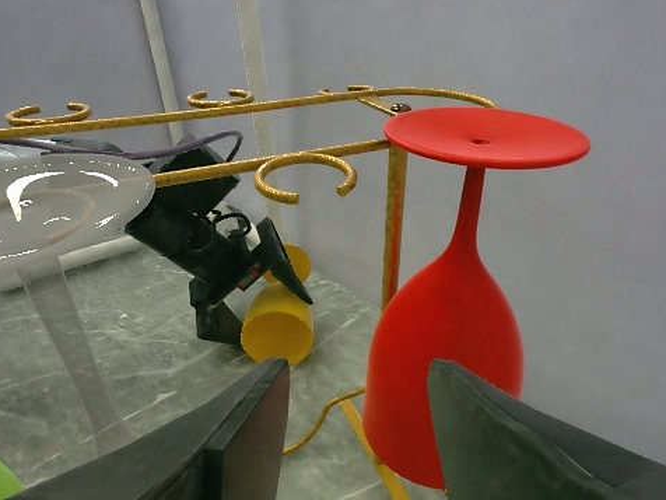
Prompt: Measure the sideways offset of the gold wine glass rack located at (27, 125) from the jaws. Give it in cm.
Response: left: 14.0 cm

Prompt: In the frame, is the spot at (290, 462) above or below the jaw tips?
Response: below

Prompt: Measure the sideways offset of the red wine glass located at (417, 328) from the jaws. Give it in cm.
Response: right: 2.9 cm

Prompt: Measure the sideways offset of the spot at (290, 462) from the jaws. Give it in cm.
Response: left: 5.5 cm

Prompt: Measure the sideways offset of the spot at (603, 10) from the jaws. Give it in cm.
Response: right: 17.4 cm

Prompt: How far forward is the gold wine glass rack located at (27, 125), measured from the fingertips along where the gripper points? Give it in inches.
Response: 4.5 in

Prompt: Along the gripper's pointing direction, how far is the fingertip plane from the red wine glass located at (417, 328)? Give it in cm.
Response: 6.2 cm

